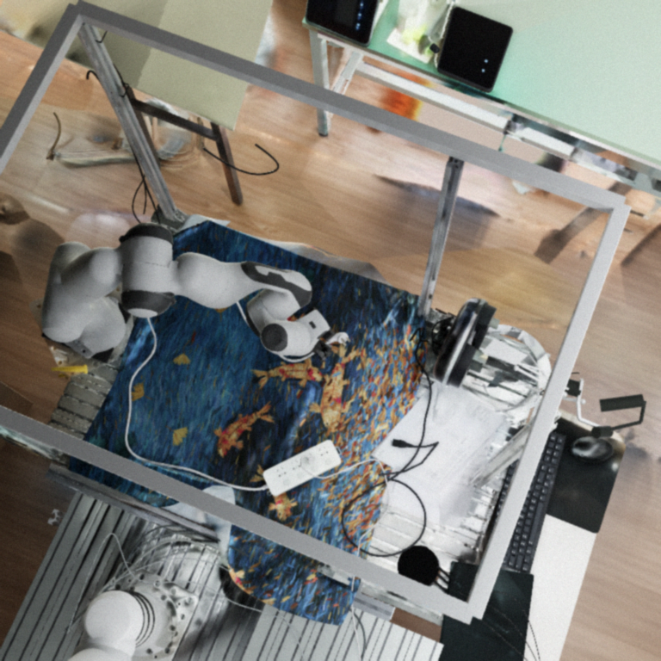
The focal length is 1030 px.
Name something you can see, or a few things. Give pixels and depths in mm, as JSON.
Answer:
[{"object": "black power cable", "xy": [430, 391], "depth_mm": 2818}, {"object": "white power strip", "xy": [331, 459], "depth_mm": 2766}, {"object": "black flat slab", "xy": [482, 41], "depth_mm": 3107}, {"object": "white papers", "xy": [457, 416], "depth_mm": 2810}]

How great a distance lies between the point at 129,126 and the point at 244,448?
923mm

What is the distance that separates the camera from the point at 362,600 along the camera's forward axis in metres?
2.623

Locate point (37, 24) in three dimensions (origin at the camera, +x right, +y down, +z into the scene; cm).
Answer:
(-93.9, -98.1, 329.2)

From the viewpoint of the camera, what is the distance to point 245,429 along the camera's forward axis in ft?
9.263

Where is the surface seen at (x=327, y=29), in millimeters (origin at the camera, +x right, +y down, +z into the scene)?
(-9, -919, 3136)

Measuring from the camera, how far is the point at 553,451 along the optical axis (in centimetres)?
277.3

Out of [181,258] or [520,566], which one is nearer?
[181,258]

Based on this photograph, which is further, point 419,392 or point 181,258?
point 419,392

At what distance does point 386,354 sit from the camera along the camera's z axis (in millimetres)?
2871

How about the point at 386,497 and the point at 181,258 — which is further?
the point at 386,497

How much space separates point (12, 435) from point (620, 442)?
159.2cm

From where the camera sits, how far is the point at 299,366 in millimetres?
2868

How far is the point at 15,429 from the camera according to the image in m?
1.759

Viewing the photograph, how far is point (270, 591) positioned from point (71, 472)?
2.037ft

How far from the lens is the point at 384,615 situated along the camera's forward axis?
8.566 ft

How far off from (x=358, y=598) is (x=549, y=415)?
3.541 feet

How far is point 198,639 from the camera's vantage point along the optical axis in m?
2.615
